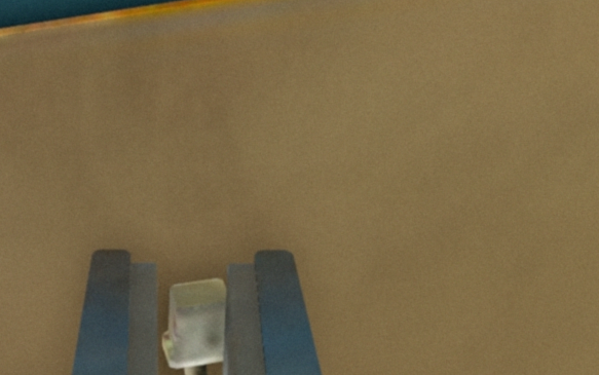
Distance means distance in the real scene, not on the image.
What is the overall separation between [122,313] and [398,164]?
0.053m

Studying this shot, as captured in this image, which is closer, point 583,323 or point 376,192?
point 376,192

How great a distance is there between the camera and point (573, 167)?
0.173 meters

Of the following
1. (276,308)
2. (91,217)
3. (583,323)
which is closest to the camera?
(276,308)

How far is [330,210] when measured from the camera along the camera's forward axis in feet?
0.535

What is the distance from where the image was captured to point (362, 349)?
0.606ft

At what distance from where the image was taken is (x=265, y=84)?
146 mm

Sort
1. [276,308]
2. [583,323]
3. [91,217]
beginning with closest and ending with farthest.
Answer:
[276,308] < [91,217] < [583,323]

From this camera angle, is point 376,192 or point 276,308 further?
point 376,192

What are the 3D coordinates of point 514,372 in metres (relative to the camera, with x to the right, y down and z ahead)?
(0.036, 0.031, 0.201)

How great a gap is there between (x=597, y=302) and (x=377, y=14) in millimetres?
75

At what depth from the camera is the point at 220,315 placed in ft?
0.452

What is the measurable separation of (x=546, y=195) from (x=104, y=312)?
77mm

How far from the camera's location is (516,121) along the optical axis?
6.45 inches

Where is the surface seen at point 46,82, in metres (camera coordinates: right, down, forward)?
(-0.029, -0.012, 0.135)

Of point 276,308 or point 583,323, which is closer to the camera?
point 276,308

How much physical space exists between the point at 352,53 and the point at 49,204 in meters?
0.042

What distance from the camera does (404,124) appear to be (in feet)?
0.517

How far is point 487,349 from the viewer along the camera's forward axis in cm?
19.5

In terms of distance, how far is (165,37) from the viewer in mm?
137

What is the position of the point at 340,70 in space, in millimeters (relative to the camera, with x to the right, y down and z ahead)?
(5, -14, 148)
